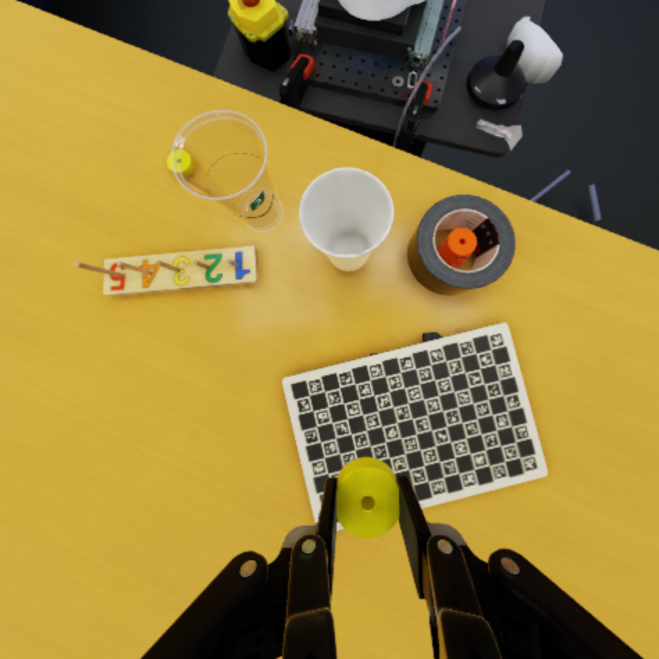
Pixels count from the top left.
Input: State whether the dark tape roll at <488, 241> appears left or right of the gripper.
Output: Confirmed: right.
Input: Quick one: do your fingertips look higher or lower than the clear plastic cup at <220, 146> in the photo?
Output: The fingertips are lower in the photo.
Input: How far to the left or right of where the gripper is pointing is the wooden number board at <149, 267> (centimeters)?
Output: Something like 29 centimeters left.
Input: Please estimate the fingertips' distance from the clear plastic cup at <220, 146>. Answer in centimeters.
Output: 35 centimeters away.
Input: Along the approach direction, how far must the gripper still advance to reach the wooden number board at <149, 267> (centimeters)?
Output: Approximately 16 centimeters.
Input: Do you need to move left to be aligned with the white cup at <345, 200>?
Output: yes
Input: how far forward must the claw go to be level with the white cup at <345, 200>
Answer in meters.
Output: I'd say 0.10 meters.
